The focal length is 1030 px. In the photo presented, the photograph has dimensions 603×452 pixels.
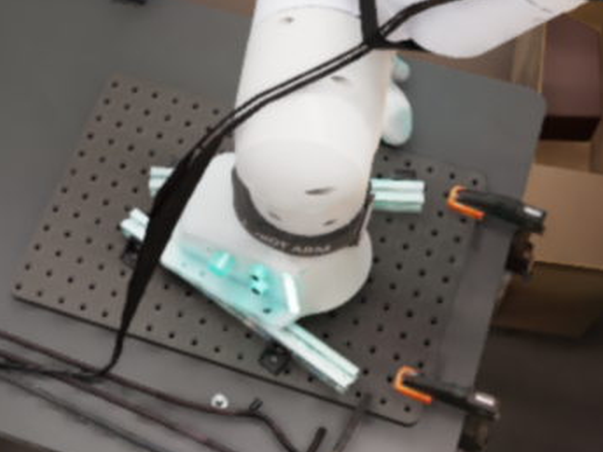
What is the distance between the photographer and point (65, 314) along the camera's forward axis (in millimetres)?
1085

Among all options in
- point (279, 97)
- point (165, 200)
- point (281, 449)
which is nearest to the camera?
point (279, 97)

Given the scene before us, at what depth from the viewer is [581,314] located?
1791mm

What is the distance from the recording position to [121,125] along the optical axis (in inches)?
47.00

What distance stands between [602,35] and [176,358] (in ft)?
4.671

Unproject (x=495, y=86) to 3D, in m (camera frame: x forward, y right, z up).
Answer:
(1.251, 0.227, 0.163)

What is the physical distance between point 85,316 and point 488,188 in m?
0.473

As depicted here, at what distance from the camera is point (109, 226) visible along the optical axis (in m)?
1.130

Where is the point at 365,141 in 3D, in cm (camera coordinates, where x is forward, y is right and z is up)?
(73.4, 4.4, 5.9)

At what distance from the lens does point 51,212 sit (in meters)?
1.136

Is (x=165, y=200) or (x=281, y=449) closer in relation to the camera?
(x=165, y=200)

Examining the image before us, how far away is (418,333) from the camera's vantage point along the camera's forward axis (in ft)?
3.555

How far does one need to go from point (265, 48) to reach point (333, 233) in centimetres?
24.5

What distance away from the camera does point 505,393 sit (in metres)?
1.838

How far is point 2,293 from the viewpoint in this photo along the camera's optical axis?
1.101 metres

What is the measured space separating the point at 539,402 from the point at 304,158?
49.08 inches

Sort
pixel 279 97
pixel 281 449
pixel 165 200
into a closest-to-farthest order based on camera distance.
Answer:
1. pixel 279 97
2. pixel 165 200
3. pixel 281 449

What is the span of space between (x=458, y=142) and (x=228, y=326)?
13.85 inches

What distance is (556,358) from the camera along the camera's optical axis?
1.872 meters

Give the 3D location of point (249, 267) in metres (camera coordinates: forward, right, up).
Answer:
(1.021, -0.051, -0.041)

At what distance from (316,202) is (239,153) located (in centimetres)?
6.5
